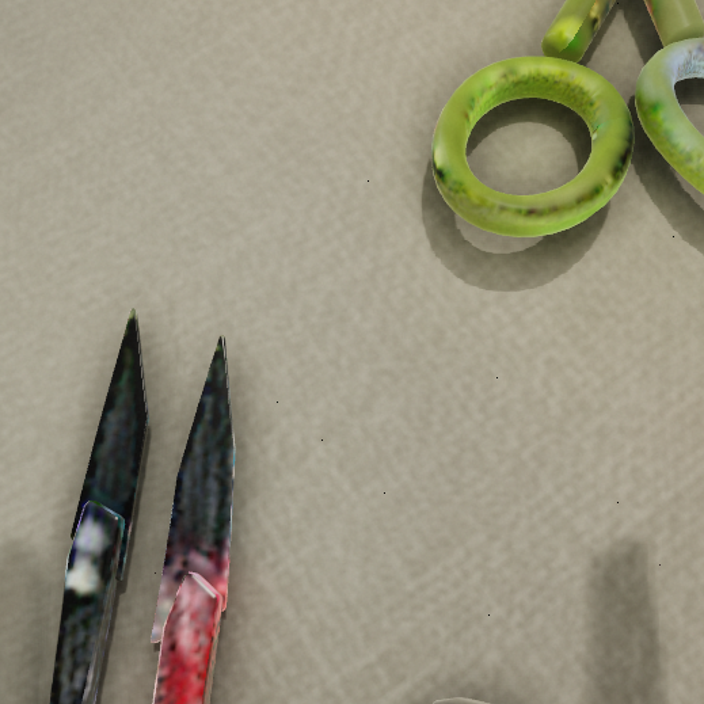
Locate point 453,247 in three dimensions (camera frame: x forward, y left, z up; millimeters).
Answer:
(139, -16, 16)

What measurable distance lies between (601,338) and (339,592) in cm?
5.5

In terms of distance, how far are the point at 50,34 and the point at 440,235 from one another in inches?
2.88

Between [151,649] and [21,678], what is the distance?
0.018m

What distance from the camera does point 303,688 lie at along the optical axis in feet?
0.398

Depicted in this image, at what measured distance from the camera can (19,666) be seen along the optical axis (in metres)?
0.122

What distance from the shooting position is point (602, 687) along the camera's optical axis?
12.1 cm

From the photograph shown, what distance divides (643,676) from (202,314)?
82 millimetres

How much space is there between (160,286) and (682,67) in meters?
0.088

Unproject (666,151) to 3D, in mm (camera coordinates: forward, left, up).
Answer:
(134, -48, 31)

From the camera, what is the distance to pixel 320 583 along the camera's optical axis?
0.125m

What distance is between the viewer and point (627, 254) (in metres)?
0.139

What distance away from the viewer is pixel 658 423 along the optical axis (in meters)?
0.131

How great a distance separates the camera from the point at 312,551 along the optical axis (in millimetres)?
126

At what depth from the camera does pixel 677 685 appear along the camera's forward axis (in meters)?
0.121

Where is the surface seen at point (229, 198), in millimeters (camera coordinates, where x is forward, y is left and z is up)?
(141, 19, 24)

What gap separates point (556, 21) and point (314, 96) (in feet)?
0.133

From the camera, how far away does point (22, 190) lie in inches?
5.56
